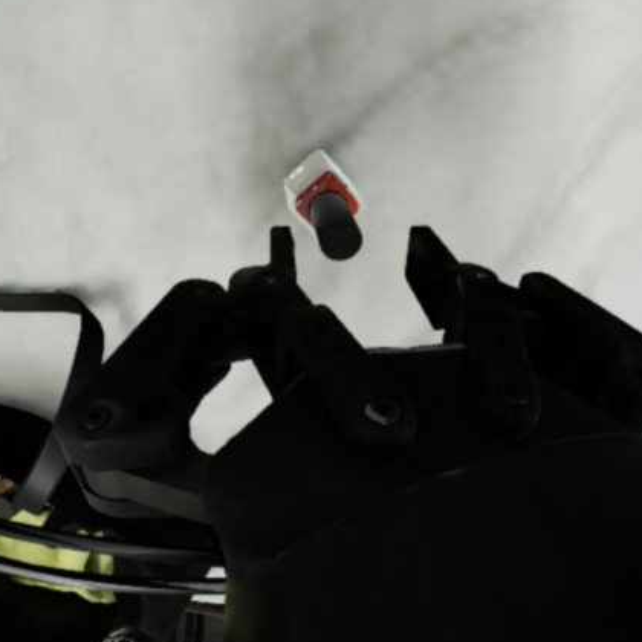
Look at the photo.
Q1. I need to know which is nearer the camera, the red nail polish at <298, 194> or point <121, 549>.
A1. point <121, 549>

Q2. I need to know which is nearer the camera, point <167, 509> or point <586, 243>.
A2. point <167, 509>

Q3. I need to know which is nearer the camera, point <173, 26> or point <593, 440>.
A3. point <593, 440>

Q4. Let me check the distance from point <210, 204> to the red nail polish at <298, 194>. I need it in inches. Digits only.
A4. 2.5

